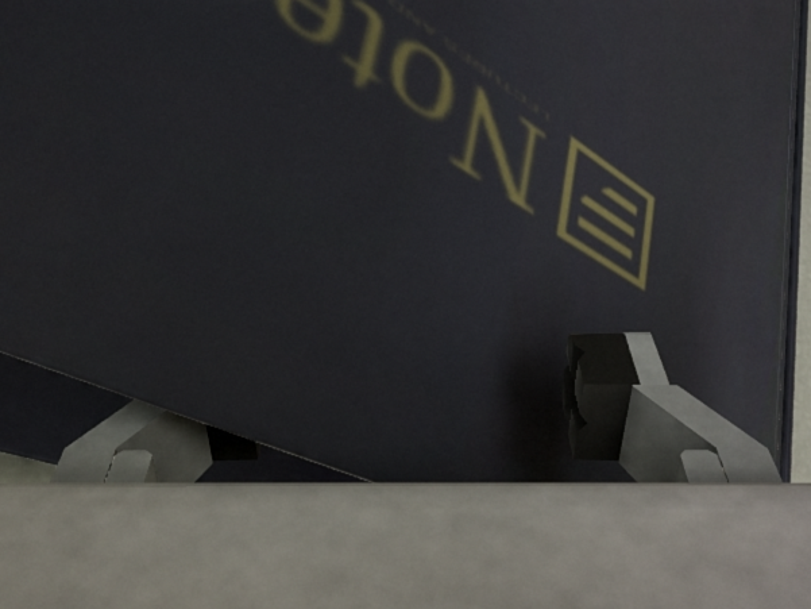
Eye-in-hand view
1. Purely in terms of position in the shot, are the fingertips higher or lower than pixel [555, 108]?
lower
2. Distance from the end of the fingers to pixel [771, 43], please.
18.5 cm
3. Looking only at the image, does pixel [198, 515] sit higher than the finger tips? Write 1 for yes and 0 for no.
0
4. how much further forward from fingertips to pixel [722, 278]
7.1 cm
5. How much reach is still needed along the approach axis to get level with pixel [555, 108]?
6.3 cm
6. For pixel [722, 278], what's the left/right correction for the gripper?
right by 8.3 cm
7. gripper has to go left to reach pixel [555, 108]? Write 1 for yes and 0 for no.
0
